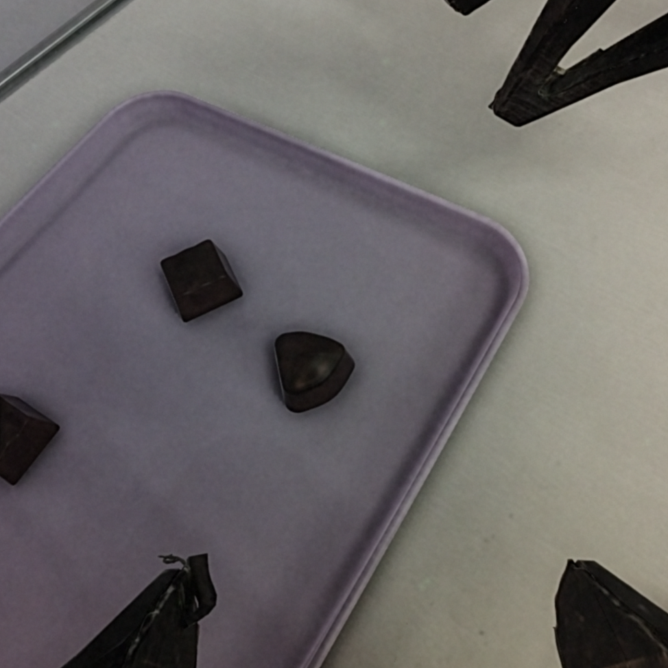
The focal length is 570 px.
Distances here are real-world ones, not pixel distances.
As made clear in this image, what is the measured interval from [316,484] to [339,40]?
0.239 m

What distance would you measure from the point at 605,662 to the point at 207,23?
35.7cm

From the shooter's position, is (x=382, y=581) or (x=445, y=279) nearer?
(x=382, y=581)

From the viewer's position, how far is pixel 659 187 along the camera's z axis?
0.810ft

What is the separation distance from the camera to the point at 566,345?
220 mm

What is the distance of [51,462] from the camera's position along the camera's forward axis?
22.1 cm

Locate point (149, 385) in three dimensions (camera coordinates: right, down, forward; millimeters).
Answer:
(-74, 21, 230)

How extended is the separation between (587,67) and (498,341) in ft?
0.310

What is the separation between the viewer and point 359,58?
303 millimetres

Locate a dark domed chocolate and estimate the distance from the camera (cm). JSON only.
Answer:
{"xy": [311, 385], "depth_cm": 20.6}

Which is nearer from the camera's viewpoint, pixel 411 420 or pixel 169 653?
pixel 169 653

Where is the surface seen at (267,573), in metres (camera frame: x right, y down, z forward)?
(-0.023, 0.082, 0.194)

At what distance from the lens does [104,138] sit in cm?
28.5

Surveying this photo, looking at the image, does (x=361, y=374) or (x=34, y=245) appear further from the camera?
(x=34, y=245)

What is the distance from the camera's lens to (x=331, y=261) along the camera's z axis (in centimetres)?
24.6

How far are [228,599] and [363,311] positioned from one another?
0.117 meters

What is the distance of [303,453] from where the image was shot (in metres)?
0.211

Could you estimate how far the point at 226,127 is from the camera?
280mm
